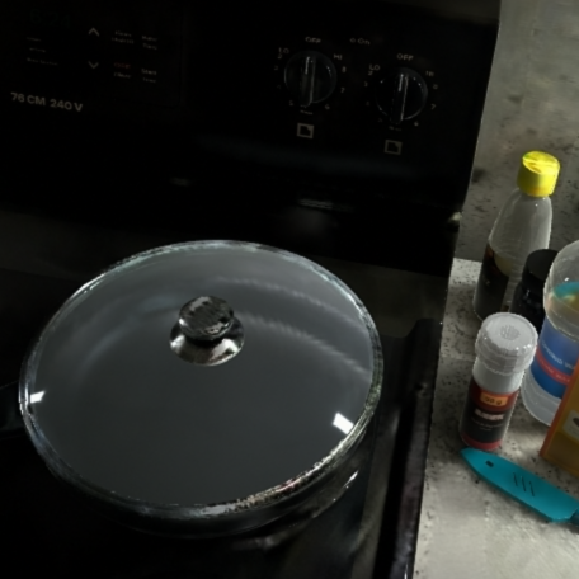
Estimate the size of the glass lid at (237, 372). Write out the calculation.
Real span ≈ 26.8 cm
Edges: (20, 409), (382, 349)
Apparent span = √((382 − 20)² + (409 − 349)²) = 367 px
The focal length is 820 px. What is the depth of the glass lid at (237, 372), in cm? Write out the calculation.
Distance from the camera = focal length × real span ÷ apparent span = 820 × 26.8 ÷ 367 = 59.9 cm
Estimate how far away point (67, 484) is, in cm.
55.5
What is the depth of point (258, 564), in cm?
59.6
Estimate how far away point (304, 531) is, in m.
0.620
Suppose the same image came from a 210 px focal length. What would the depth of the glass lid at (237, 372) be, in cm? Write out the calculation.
Distance from the camera = focal length × real span ÷ apparent span = 210 × 26.8 ÷ 367 = 15.3 cm
